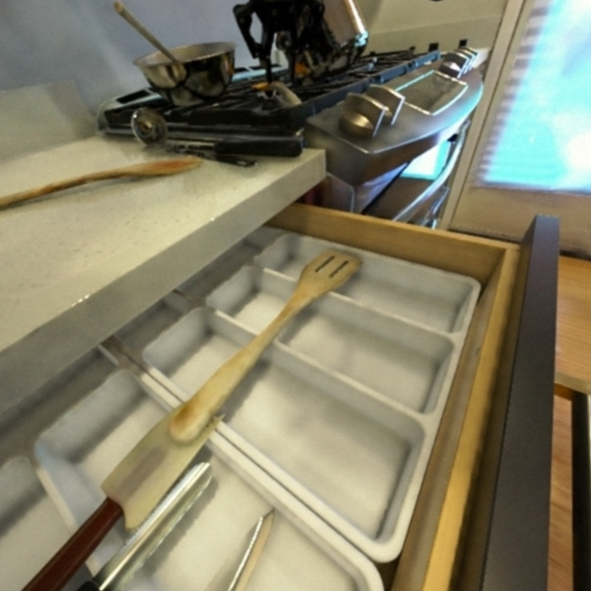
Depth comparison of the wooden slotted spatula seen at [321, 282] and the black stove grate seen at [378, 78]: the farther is the black stove grate.
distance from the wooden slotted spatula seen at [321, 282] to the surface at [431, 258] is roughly 14 cm
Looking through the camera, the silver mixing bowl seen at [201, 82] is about 47 cm away.
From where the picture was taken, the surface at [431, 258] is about 33 cm away.
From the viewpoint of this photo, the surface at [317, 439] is 24 cm away.
